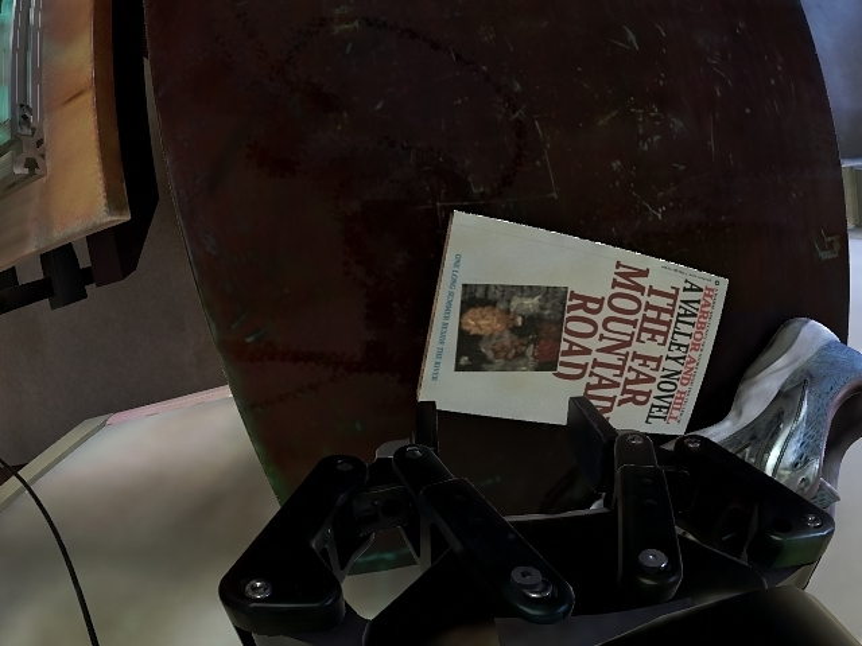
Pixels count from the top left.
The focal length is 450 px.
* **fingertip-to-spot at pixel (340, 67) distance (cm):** 19.9
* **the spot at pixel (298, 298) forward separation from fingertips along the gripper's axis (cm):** 8.1
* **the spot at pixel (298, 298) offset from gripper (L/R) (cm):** 9.9 to the left
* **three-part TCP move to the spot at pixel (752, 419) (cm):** 18.3 to the right, then 3.6 down, then 5.1 forward
